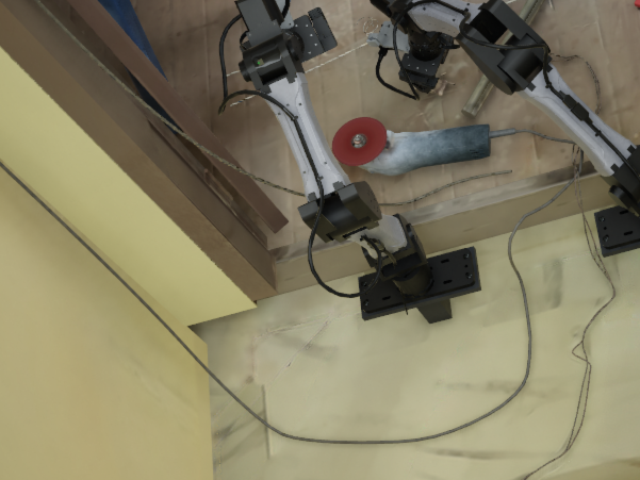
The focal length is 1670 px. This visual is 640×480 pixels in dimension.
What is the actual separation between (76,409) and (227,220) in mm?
444

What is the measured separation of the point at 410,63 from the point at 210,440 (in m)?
0.75

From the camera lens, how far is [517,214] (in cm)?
287.7

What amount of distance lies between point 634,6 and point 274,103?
847 mm

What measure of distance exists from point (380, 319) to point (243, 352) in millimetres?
267

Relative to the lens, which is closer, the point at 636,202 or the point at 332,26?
the point at 636,202

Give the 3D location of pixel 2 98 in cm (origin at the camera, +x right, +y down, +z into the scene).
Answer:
(-45.0, -20.1, 237.1)

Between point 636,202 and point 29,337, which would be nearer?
point 29,337

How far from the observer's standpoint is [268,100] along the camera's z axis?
2.40 metres

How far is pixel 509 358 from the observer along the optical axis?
9.243ft

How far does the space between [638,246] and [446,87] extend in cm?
51.8

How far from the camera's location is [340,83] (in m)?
3.11

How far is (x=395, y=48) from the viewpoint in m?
2.72

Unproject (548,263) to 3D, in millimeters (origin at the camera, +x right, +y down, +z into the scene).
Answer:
(395, 40, 2871)

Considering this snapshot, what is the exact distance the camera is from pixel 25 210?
2.53 metres

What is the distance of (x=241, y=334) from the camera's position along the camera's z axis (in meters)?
3.05

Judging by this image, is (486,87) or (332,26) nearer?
(486,87)

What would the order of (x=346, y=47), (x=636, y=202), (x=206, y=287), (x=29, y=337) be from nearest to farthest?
(x=29, y=337) < (x=636, y=202) < (x=206, y=287) < (x=346, y=47)

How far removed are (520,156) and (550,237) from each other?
0.15 metres

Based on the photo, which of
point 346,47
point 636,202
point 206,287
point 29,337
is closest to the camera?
point 29,337

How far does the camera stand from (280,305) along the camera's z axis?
9.998 ft

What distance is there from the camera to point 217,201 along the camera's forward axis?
2762mm

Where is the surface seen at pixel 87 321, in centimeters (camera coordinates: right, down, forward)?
(-36.5, 12.9, 263.1)
